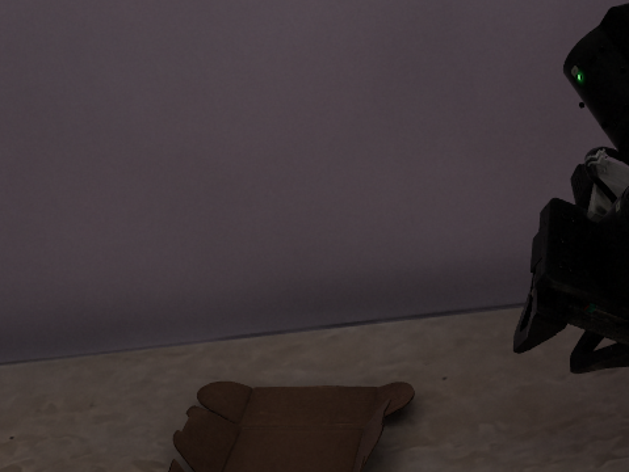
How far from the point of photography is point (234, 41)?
109.6cm

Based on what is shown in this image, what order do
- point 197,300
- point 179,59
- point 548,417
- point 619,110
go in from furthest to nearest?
point 197,300 > point 179,59 > point 548,417 > point 619,110

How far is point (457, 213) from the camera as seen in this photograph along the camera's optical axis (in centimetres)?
116.6

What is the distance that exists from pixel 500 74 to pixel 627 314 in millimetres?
452

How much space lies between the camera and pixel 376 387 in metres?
1.037

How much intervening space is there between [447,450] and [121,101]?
1.394ft

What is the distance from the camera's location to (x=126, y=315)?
119.2 cm

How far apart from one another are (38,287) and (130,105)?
200mm

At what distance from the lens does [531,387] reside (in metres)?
1.017

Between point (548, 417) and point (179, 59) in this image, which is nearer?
point (548, 417)

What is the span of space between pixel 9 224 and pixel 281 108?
0.892 feet

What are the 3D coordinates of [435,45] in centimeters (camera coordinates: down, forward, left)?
(-16.8, 110.5, -10.6)

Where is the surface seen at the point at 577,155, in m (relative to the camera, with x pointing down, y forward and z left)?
(-0.074, 1.149, -0.241)

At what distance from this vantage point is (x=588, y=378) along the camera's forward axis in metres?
1.021

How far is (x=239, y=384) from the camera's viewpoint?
3.448ft

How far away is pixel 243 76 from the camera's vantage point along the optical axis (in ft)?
3.637

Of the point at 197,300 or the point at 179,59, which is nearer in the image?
the point at 179,59
